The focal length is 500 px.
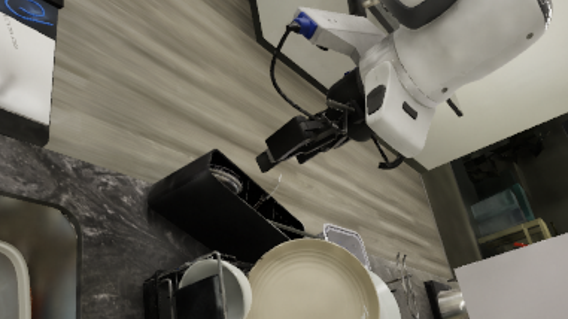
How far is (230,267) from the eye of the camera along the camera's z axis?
0.717 m

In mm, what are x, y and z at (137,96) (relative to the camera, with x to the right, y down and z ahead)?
(-661, -286, 2341)

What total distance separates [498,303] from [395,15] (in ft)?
1.216

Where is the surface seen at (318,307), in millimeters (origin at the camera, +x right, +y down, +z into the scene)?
(56, 243, 810)

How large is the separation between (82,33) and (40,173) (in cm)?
165.6

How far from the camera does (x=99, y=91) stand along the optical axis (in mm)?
2154

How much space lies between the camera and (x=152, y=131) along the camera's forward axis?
2322 mm

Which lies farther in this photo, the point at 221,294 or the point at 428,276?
the point at 428,276

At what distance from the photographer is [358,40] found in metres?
0.535

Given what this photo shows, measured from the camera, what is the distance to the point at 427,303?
5.999 ft

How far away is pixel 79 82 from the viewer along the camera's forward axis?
2087 mm

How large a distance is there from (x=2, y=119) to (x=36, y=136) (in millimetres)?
60

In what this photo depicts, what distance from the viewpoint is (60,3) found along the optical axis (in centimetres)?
107.9

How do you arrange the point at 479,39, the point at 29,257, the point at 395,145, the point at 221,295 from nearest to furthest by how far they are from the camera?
the point at 479,39 → the point at 395,145 → the point at 221,295 → the point at 29,257

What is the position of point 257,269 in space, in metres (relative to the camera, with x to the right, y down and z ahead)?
(-0.043, 0.176, 0.805)

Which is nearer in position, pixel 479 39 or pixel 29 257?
pixel 479 39

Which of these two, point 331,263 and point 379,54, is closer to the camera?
point 379,54

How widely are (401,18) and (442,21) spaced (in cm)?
3.7

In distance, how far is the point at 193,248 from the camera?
36.75 inches

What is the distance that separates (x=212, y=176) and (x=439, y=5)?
0.471m

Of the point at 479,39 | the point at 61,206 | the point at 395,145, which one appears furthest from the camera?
the point at 61,206

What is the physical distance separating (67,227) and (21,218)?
0.068m

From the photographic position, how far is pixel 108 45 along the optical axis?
2319mm
